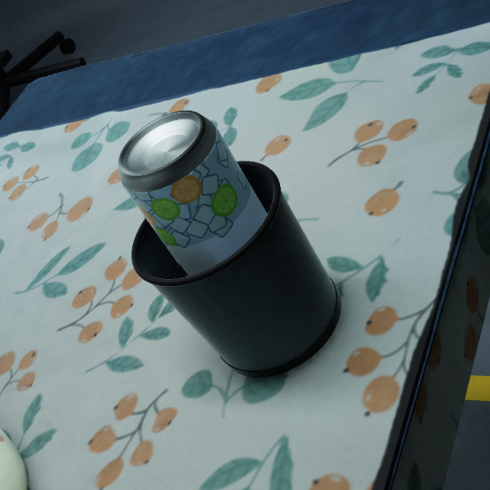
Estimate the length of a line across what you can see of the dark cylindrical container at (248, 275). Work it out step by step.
True size ≈ 8.0 cm
Edges: (183, 316), (307, 239)
Apparent size = √((307 − 183)² + (316 − 239)²) = 146 px
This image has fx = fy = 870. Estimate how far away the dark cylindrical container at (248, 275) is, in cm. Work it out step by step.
Distance from the camera = focal length × true size / apparent size = 870 × 8.0 / 146 = 47.7 cm
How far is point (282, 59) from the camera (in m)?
0.766
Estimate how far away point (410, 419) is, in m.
0.436
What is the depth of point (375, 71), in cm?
67.1
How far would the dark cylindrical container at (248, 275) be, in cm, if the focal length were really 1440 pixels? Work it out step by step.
Distance from the camera = focal length × true size / apparent size = 1440 × 8.0 / 146 = 78.9 cm
